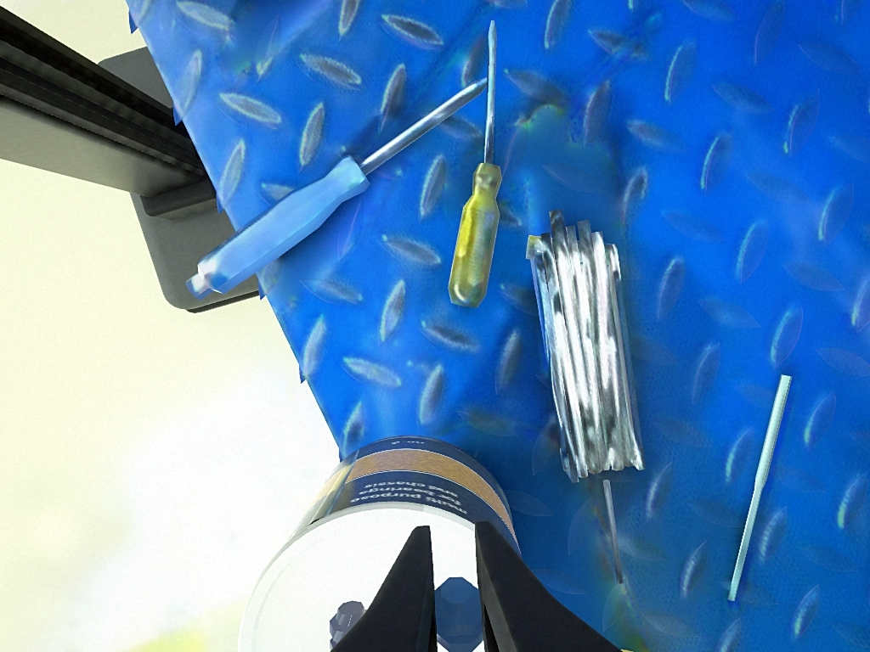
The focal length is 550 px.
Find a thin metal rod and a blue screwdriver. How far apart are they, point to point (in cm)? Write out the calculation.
Thin metal rod: at (782, 389), depth ~ 26.6 cm
Blue screwdriver: at (302, 210), depth ~ 24.5 cm
Difference in the image plane ~ 24.3 cm
Depth difference = 26.6 - 24.5 = 2.1 cm
Total distance = sqrt(difference in the image plane**2 + depth difference**2) = sqrt(24.3**2 + 2.1**2) = 24.4 cm
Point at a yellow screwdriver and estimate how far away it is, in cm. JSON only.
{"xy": [477, 246], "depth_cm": 24.5}
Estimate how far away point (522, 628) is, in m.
0.067
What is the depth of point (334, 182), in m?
0.245
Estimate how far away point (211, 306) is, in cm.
110.5
